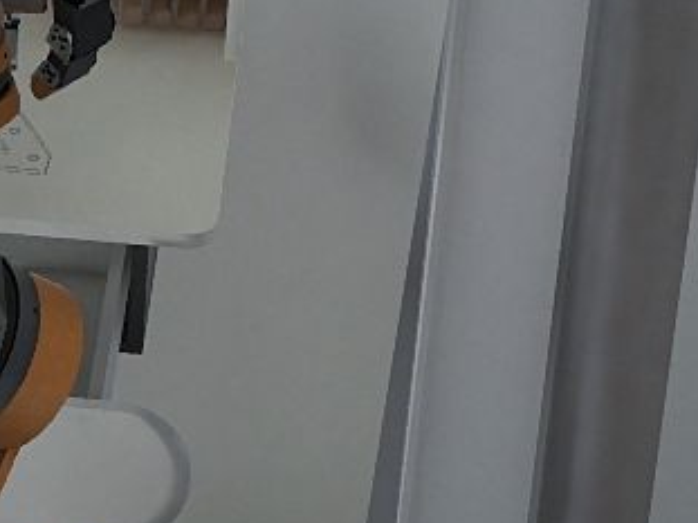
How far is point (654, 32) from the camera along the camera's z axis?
2.830 metres

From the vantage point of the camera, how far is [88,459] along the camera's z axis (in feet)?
10.402

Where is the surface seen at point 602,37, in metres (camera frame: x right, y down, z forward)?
(0.199, -0.176, 3.493)

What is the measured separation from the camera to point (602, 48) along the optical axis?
3.476m

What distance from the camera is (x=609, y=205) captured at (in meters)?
3.175

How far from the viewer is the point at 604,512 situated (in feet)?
9.503

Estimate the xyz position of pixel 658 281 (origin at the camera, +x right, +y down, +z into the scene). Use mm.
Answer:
(179, 12, 2574)

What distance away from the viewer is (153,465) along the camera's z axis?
124.85 inches

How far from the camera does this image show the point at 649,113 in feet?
9.192

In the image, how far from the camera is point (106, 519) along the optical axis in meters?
3.198

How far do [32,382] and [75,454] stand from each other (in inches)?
34.56

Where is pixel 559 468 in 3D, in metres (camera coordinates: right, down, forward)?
(0.168, 0.164, 3.553)

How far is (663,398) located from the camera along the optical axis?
8.041 feet
